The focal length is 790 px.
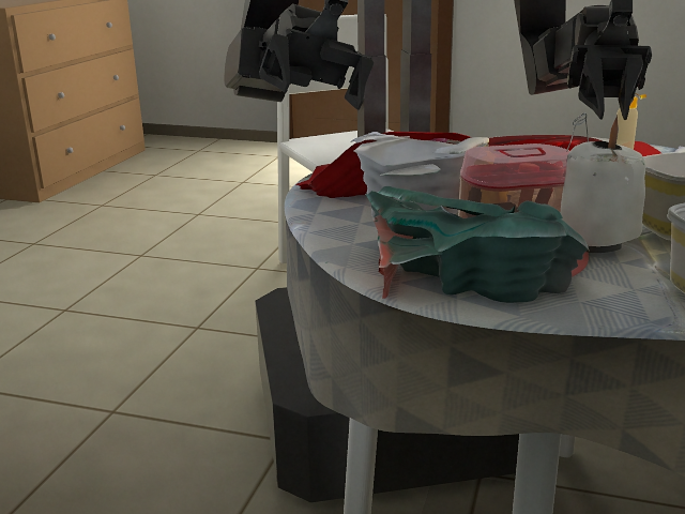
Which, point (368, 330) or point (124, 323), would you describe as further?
point (124, 323)

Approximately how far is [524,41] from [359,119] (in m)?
0.40

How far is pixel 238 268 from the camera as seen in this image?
2806 mm

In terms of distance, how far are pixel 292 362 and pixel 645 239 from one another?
0.88 meters

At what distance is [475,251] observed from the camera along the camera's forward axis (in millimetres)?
894

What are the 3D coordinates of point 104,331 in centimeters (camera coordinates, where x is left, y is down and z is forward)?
(71.4, 22.3, 239.0)

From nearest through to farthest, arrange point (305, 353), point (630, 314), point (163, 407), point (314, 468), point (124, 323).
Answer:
point (630, 314) < point (305, 353) < point (314, 468) < point (163, 407) < point (124, 323)

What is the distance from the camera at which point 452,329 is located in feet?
2.88

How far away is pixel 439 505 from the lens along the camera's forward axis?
1643 mm

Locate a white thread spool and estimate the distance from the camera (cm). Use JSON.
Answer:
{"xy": [612, 176], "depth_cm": 95.7}

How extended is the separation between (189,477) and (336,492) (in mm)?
349

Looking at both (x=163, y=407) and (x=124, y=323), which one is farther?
(x=124, y=323)

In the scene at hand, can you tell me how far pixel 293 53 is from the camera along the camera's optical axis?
3.580ft

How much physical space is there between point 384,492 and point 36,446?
83.6 cm

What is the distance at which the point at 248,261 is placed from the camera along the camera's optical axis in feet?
9.38

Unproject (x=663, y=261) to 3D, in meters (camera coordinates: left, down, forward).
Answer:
(-0.410, 0.006, 0.998)

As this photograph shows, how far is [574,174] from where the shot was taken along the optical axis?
3.239 ft

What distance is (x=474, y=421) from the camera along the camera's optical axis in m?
0.90
